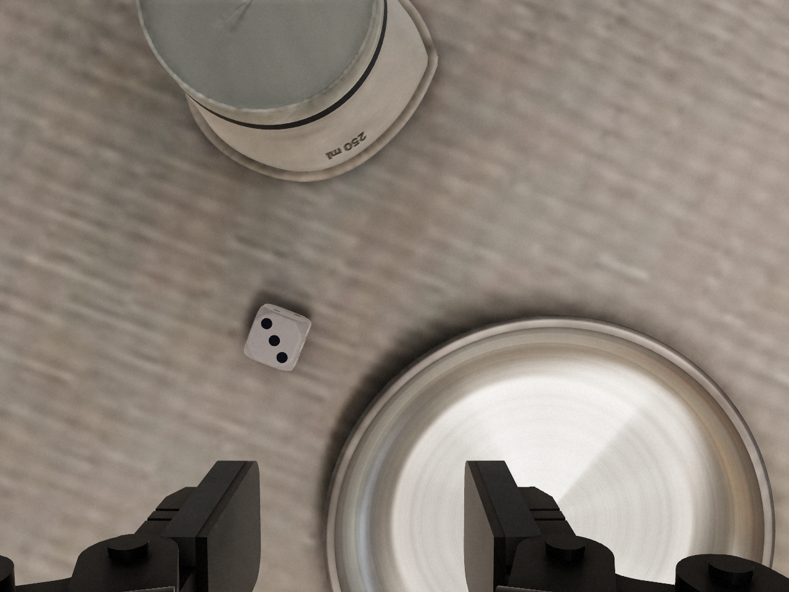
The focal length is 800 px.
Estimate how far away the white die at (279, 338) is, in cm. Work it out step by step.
Real size ≈ 1.6 cm
Endpoints: (251, 327), (302, 347)
Size in pixels = √((302 − 251)² + (347 − 327)²) = 55 px
Depth = focal length × real size / size in pixels = 800 × 1.6 / 55 = 23.3 cm
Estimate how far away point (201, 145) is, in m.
0.249
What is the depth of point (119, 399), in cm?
25.7
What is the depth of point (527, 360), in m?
0.251
